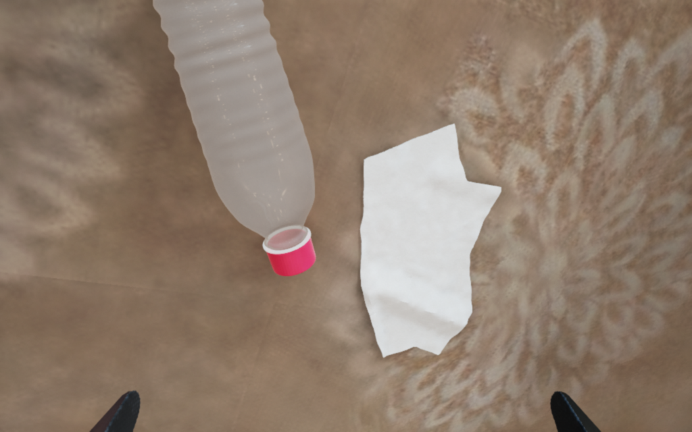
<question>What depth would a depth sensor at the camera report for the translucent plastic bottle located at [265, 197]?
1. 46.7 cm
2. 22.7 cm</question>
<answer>2.</answer>
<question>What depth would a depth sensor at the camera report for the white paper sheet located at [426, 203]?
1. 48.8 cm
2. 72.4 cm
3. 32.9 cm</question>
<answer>3.</answer>
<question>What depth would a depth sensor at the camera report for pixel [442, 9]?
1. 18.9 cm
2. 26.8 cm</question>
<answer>2.</answer>
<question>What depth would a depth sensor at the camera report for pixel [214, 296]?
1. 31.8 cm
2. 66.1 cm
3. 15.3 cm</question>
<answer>1.</answer>
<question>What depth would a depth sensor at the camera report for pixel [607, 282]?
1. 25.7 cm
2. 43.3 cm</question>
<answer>2.</answer>
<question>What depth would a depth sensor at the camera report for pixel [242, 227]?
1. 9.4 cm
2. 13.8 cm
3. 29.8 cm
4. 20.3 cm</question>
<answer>3.</answer>
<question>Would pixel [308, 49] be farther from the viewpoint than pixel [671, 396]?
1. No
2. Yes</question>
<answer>1.</answer>
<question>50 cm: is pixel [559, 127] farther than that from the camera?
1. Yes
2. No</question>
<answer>2.</answer>
